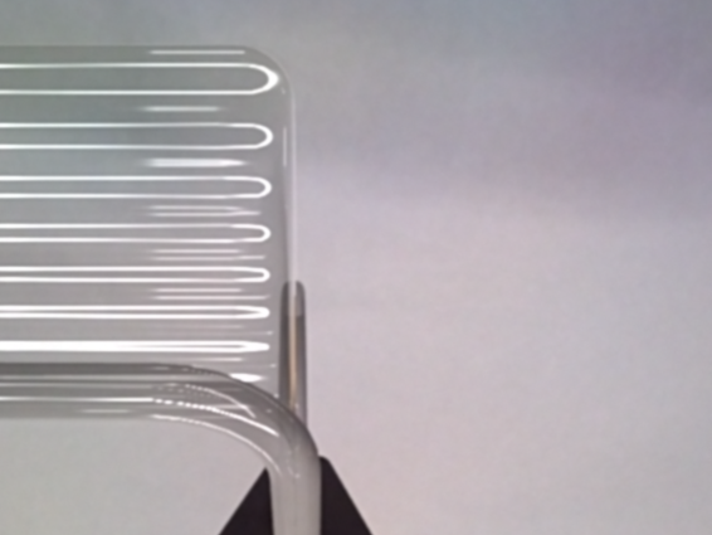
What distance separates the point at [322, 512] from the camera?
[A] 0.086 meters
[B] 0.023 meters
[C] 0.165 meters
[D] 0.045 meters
A
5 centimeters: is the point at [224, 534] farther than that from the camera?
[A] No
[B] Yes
B
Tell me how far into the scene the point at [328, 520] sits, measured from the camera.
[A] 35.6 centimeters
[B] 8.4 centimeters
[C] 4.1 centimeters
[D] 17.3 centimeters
B
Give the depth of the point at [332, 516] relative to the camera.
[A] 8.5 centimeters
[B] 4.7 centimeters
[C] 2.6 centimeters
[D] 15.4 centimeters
A
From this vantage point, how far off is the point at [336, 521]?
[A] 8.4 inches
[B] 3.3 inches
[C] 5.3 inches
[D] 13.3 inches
B
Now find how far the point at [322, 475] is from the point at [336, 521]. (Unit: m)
0.016 meters
